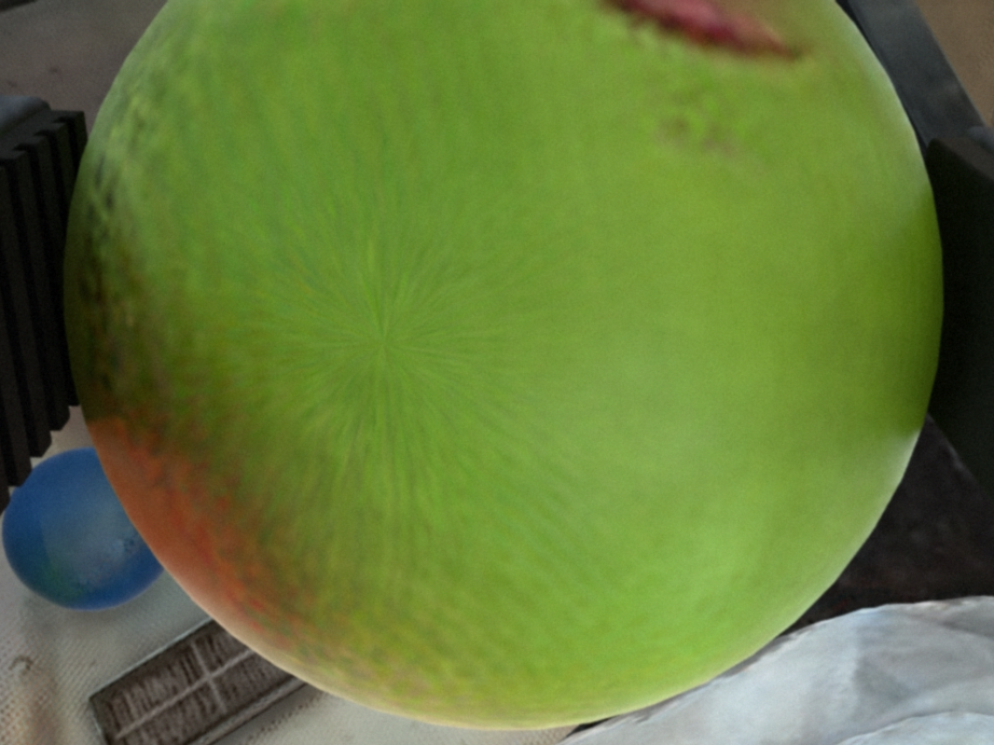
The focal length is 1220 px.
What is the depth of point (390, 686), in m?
0.084
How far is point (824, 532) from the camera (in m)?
0.083
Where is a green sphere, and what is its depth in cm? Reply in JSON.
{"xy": [389, 455], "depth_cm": 7.1}
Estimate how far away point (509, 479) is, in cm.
7.1
